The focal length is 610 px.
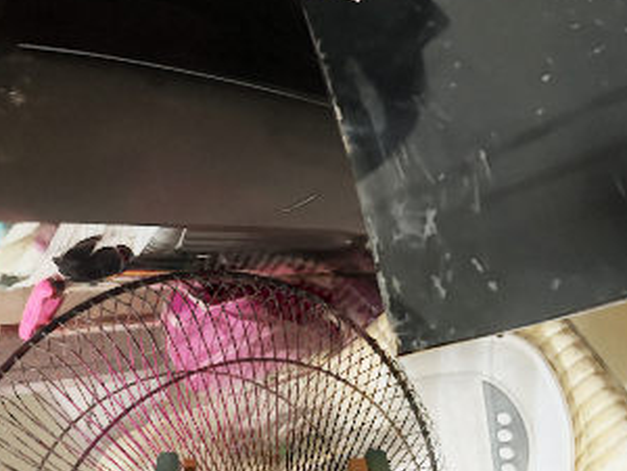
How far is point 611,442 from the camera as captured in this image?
1.740 feet

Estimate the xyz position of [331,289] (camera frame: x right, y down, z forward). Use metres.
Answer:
(0.033, 0.101, 1.130)

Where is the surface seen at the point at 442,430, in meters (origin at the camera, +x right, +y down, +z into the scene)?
(0.144, 0.206, 0.628)

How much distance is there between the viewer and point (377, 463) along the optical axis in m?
0.107

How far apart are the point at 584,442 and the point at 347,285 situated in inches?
26.29

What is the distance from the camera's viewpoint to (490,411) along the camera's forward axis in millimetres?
588

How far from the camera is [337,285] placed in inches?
45.35

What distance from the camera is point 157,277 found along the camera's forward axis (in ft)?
1.277

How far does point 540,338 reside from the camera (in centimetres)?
59.8

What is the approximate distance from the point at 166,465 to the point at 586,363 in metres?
0.554

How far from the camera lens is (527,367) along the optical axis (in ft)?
1.880

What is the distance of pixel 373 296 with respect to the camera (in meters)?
1.193

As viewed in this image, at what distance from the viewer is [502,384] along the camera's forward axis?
1.914 ft

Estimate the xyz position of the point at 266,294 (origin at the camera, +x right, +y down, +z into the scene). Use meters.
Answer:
(-0.079, 0.099, 1.017)
